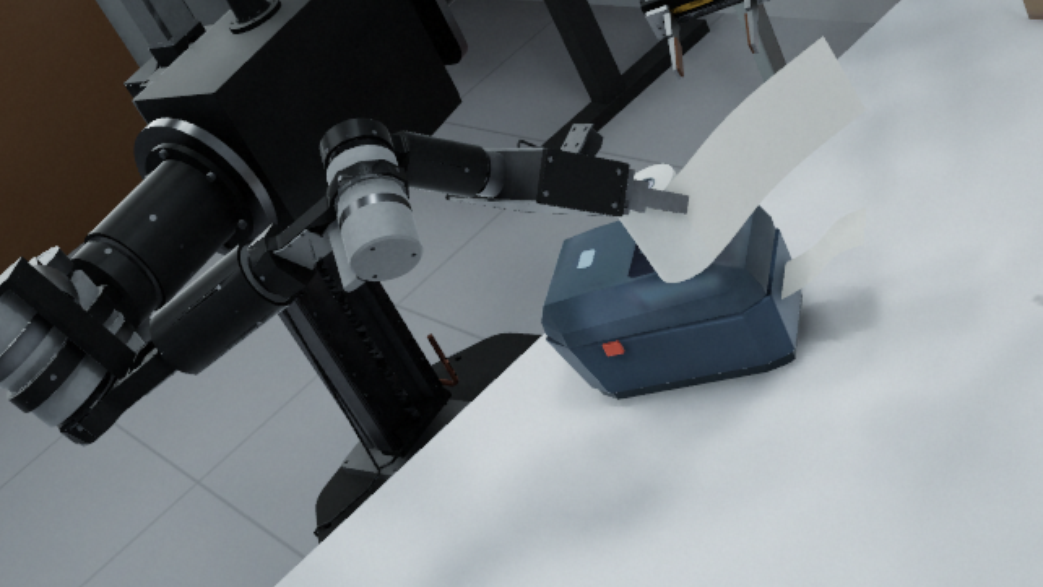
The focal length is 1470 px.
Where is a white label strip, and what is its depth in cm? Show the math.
Location: (806, 267)
Opposite edges: (783, 280), (865, 220)
Span in pixels = √((865 - 783)² + (280 - 220)²) = 102 px
Real span ≈ 10.3 cm
Distance = focal length × real span / span in pixels = 1470 × 10.3 / 102 = 148.4 cm
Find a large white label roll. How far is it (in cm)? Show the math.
Location: (715, 168)
Opposite edges: (638, 245), (852, 87)
Span in pixels = √((852 - 638)² + (245 - 87)²) = 266 px
Real span ≈ 24.4 cm
Distance = focal length × real span / span in pixels = 1470 × 24.4 / 266 = 134.8 cm
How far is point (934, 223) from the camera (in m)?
1.504
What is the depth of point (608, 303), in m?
1.436
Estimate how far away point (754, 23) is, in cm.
153.4
